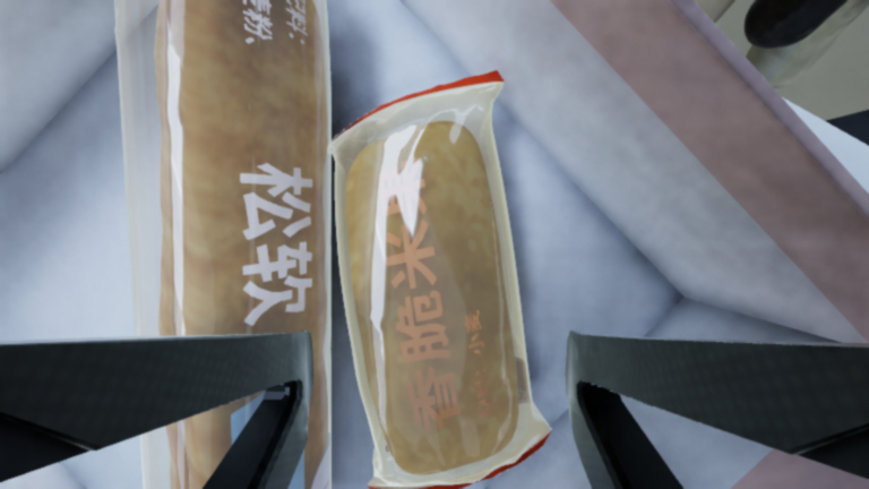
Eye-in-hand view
Gripper-to-oblong wrapped snack at (437, 174) alignment offset, please. Answer: 0.000 m right, 0.041 m up
Gripper-to-spot at pixel (125, 251) alignment offset, please. Answer: 0.100 m left, 0.019 m up
Gripper-to-spot at pixel (111, 234) alignment offset, please. Answer: 0.104 m left, 0.024 m up
Gripper-to-spot at pixel (79, 146) alignment offset, please. Answer: 0.112 m left, 0.052 m up
